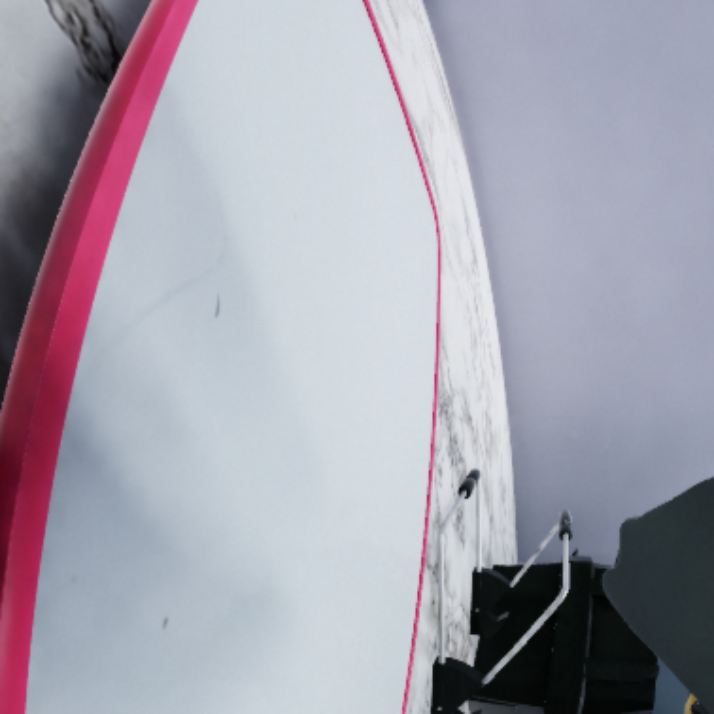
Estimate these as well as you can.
Input: hey which is further back, the whiteboard at pixel 291,263 or point 667,435
Output: point 667,435
Input: Checking: how far is the whiteboard at pixel 291,263 from the wire stand at pixel 456,677 (centimetres)? Roughly is fine. Number only.
Output: 34
Input: Which is the far one, the wire stand at pixel 456,677 or point 244,429?
Output: wire stand at pixel 456,677
Input: I need the actual distance from point 435,153 to point 582,237, not the on-screen one. I need it in centimetres. Roughly is fine. Number only.
Output: 27
Input: is point 50,616 further away than 4 cm from cam
True or false?
Output: True.
Input: Estimate how far from the lens point 244,212 is. I need it in centimetres. Roughly is fine. Number only.
Output: 10
